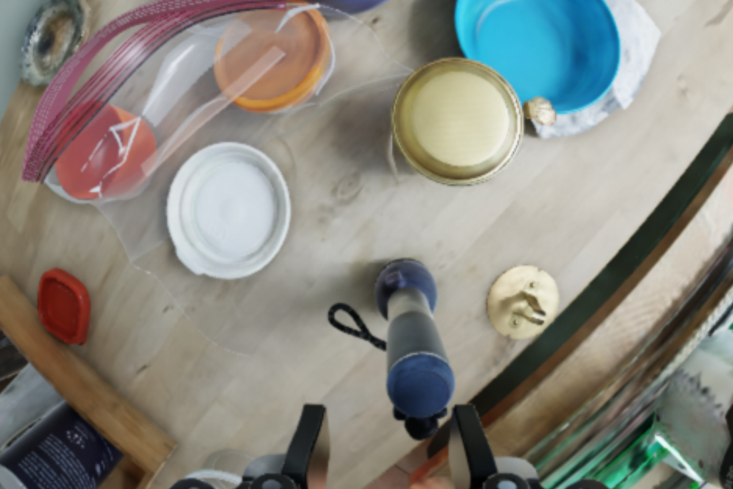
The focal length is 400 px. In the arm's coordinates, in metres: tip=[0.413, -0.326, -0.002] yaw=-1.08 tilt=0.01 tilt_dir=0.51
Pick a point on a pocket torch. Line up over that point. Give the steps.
Pocket torch: pixel (410, 361)
Where the gripper would land: (390, 398)
Error right in the picture ≈ 0.007 m
Error up in the picture ≈ 0.015 m
Picture right, in the arm's axes = (cos(yaw), sin(yaw)) = (cos(-1.08), sin(-1.08)) = (0.471, -0.882)
Picture up, in the arm's axes = (-sin(yaw), cos(yaw)) = (0.882, 0.471)
Move = error right × picture right + error up × picture up = 0.007 × (0.471, -0.882) + 0.015 × (0.882, 0.471) = (0.017, 0.001) m
New position = tip + move = (0.413, -0.326) + (0.017, 0.001) = (0.430, -0.325) m
Length of the move = √(0.017² + 0.001²) = 0.017 m
Lined up already (within 0.02 m)? 0.017 < 0.02, so yes
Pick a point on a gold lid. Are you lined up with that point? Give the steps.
Gold lid: pixel (516, 302)
Where the gripper would land: (390, 398)
Error right in the picture ≈ 0.096 m
Error up in the picture ≈ -0.007 m (measured in the arm's xy plane; from this camera angle, the point appears above the landing spot)
Picture right, in the arm's axes = (cos(yaw), sin(yaw)) = (cos(-1.08), sin(-1.08)) = (0.471, -0.882)
Picture up, in the arm's axes = (-sin(yaw), cos(yaw)) = (0.882, 0.471)
Move = error right × picture right + error up × picture up = 0.096 × (0.471, -0.882) + (-0.007) × (0.882, 0.471) = (0.039, -0.088) m
New position = tip + move = (0.413, -0.326) + (0.039, -0.088) = (0.452, -0.414) m
Length of the move = √(0.039² + (-0.088)²) = 0.096 m
Lined up (within 0.02 m)? 0.096 ≥ 0.02, so no
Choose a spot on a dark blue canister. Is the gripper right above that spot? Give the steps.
Dark blue canister: pixel (72, 456)
Where the gripper would land: (390, 398)
Error right in the picture ≈ -0.264 m
Error up in the picture ≈ -0.119 m
Picture right, in the arm's axes = (cos(yaw), sin(yaw)) = (cos(-1.08), sin(-1.08)) = (0.471, -0.882)
Picture up, in the arm's axes = (-sin(yaw), cos(yaw)) = (0.882, 0.471)
Move = error right × picture right + error up × picture up = -0.264 × (0.471, -0.882) + (-0.119) × (0.882, 0.471) = (-0.229, 0.177) m
New position = tip + move = (0.413, -0.326) + (-0.229, 0.177) = (0.184, -0.149) m
Length of the move = √((-0.229)² + 0.177²) = 0.289 m
Lined up (within 0.02 m)? 0.289 ≥ 0.02, so no
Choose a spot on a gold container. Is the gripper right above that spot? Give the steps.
Gold container: pixel (452, 100)
Where the gripper would land: (390, 398)
Error right in the picture ≈ 0.032 m
Error up in the picture ≈ 0.124 m
Picture right, in the arm's axes = (cos(yaw), sin(yaw)) = (cos(-1.08), sin(-1.08)) = (0.471, -0.882)
Picture up, in the arm's axes = (-sin(yaw), cos(yaw)) = (0.882, 0.471)
Move = error right × picture right + error up × picture up = 0.032 × (0.471, -0.882) + 0.124 × (0.882, 0.471) = (0.124, 0.030) m
New position = tip + move = (0.413, -0.326) + (0.124, 0.030) = (0.537, -0.296) m
Length of the move = √(0.124² + 0.030²) = 0.128 m
Lined up (within 0.02 m)? 0.128 ≥ 0.02, so no
